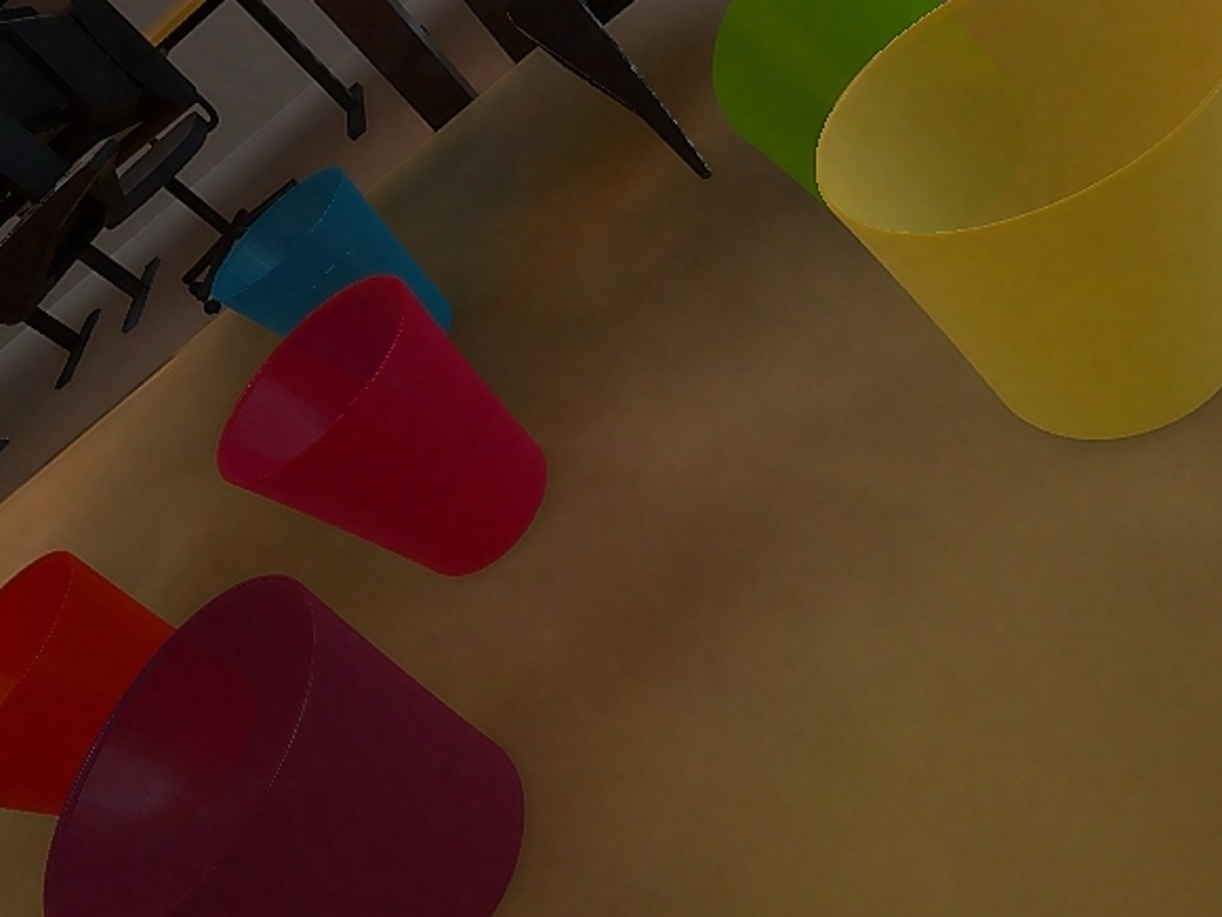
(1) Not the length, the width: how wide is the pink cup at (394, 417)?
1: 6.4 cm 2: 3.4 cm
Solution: 1
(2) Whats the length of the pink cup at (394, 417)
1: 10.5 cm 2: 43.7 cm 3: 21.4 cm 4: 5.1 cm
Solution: 1
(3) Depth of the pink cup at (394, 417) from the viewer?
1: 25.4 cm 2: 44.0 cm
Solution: 1
